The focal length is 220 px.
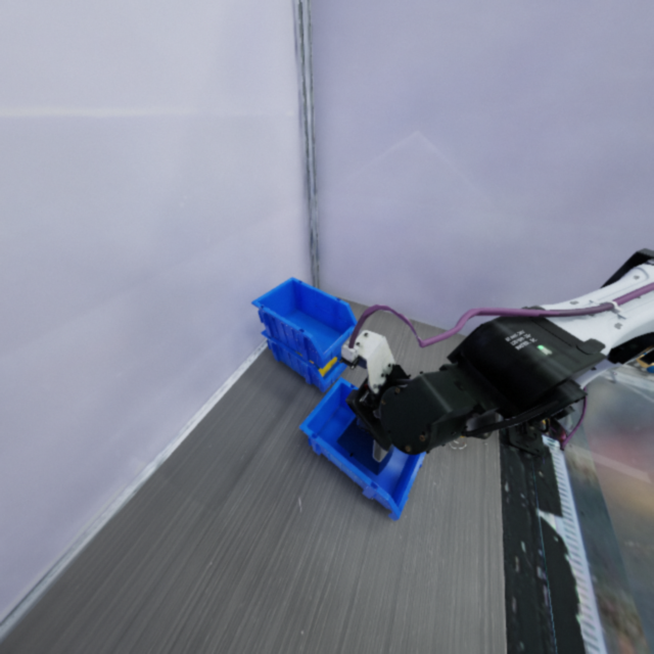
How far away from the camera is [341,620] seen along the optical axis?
0.36 metres

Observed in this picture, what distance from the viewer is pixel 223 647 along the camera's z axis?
1.115ft

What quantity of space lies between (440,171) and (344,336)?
50.2 cm

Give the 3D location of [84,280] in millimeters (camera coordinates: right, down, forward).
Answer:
(-363, -69, 332)

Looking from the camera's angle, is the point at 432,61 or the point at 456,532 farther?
the point at 432,61

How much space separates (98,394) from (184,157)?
45.1 cm

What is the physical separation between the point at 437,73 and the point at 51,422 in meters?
0.98

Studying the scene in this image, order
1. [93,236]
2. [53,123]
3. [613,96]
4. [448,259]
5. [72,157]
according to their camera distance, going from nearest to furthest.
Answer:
[53,123] → [72,157] → [93,236] → [613,96] → [448,259]

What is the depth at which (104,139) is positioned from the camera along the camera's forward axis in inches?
12.03

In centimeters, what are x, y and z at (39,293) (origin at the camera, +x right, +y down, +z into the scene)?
(-38.4, -4.4, 29.6)

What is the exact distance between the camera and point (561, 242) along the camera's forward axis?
0.57m

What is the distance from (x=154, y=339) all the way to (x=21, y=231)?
0.769 ft

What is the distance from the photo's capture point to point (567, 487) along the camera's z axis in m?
0.48

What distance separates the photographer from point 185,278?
0.47 m

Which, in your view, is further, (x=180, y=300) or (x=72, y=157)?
(x=180, y=300)

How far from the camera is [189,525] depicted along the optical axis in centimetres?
43.8

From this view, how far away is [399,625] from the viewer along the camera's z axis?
0.35 m

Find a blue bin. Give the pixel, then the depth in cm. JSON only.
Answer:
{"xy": [319, 315], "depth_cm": 65.9}
